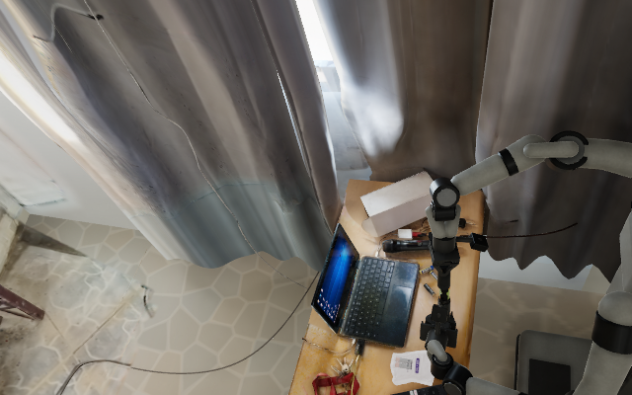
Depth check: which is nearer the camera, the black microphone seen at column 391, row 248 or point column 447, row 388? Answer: Point column 447, row 388.
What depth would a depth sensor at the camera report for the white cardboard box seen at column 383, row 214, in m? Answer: About 1.81 m.
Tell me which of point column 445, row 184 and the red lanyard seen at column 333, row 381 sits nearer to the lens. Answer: Point column 445, row 184.
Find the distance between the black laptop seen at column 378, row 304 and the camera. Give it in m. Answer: About 1.68 m.
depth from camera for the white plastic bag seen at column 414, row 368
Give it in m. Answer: About 1.53 m.
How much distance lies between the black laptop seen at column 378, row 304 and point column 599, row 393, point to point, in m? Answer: About 0.73 m.
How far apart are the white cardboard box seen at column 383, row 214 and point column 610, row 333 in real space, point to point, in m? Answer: About 0.88 m.
